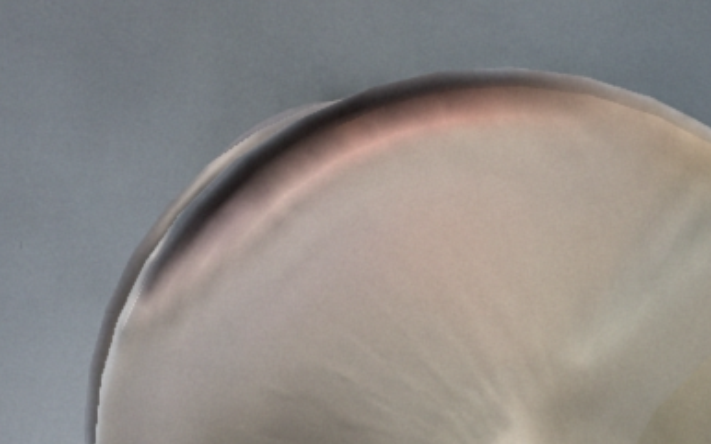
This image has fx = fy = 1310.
What is the true 3D distance from the spot at pixel (297, 433) to the spot at pixel (693, 148)? Tell me briefly. -> Estimated: 1.1 inches.
For the spot at pixel (100, 61) and the spot at pixel (454, 163), which is farther from the camera? Tell me briefly. -> It would be the spot at pixel (100, 61).
Compare the depth of the spot at pixel (297, 433) and the spot at pixel (630, 58). Which is farther? Tell me briefly. -> It's the spot at pixel (630, 58).
Okay, the spot at pixel (693, 148) versus the spot at pixel (50, 133): which one's closer to the camera? Tell me briefly. -> Going with the spot at pixel (693, 148).
